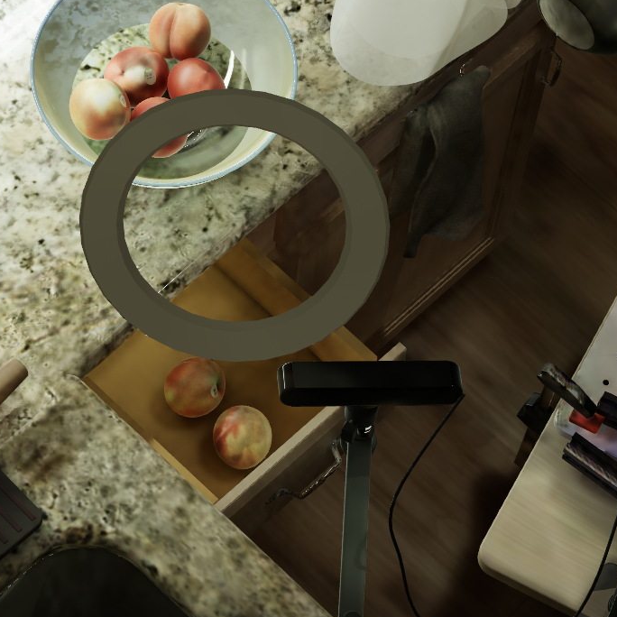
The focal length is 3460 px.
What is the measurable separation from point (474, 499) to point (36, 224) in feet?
3.568

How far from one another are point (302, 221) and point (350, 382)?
0.731 meters

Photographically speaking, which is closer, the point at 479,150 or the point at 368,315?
the point at 479,150

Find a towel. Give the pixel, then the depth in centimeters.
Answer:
(446, 199), 411.3 centimeters

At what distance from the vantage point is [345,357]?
12.582 feet

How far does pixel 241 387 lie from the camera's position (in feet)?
12.689

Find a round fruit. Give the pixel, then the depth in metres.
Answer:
(194, 399), 3.798 metres

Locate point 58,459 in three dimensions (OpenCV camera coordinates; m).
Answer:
(-0.263, 0.158, 3.630)

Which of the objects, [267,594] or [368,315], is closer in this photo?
[267,594]

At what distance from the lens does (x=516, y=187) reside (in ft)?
14.957

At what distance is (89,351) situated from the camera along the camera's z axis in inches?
145.30

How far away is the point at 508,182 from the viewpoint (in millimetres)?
4521

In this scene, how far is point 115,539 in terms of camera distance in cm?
359.7

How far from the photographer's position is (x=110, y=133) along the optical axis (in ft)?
12.261

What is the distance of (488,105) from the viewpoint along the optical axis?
167.31 inches

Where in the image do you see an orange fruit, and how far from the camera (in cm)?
[175, 25], 377.7 cm

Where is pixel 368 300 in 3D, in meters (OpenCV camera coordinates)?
(0.077, -0.010, 4.438)

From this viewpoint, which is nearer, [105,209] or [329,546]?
[105,209]

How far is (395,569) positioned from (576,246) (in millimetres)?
560

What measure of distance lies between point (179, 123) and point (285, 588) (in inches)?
61.40
